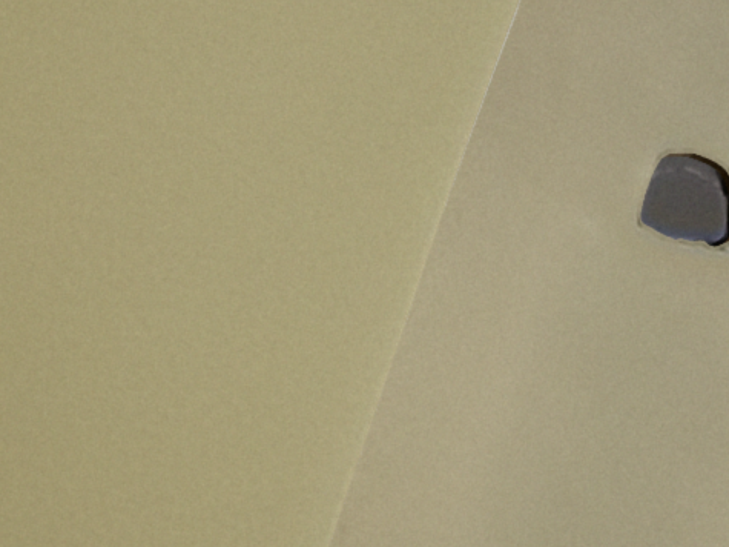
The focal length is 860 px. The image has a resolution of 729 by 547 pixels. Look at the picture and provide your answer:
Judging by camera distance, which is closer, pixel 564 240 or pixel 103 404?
pixel 103 404

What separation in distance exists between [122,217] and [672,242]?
0.353 meters

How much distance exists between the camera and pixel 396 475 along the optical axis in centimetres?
47.6

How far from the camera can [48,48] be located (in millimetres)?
241

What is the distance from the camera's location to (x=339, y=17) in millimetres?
243

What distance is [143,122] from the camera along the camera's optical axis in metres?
0.239

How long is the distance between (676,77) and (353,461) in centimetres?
37.5

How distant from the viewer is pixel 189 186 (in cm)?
23.8

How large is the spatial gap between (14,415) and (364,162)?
106 millimetres

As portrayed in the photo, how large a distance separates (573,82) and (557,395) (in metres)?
0.187

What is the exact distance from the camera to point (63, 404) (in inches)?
9.14

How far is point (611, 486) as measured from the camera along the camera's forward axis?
47.6 centimetres

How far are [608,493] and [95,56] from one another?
36.2cm

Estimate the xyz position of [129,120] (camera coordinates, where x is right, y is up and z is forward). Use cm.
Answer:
(-6.0, 4.0, 23.9)

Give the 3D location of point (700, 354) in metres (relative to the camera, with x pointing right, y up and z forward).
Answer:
(0.197, -0.049, 0.485)

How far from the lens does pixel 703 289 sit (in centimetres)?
48.9

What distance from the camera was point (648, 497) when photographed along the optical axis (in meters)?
0.476

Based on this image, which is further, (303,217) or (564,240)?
(564,240)

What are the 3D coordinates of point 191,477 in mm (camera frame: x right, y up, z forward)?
(-42, -50, 231)

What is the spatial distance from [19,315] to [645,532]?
36.6 centimetres
